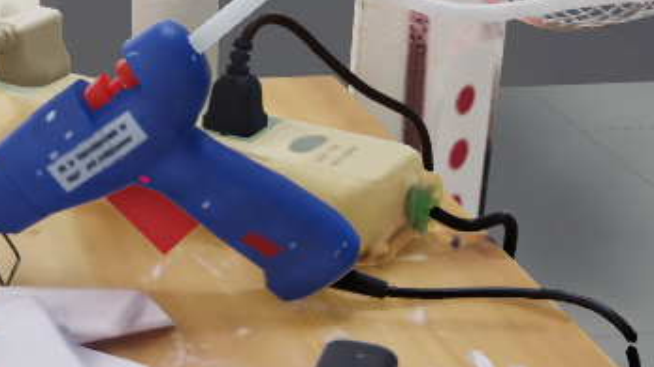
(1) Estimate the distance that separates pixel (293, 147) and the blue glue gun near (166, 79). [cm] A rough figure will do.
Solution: ~9 centimetres
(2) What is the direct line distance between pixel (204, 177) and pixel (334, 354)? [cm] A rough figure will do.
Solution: Approximately 8 centimetres.
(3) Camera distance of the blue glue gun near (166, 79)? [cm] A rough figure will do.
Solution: About 49 centimetres.
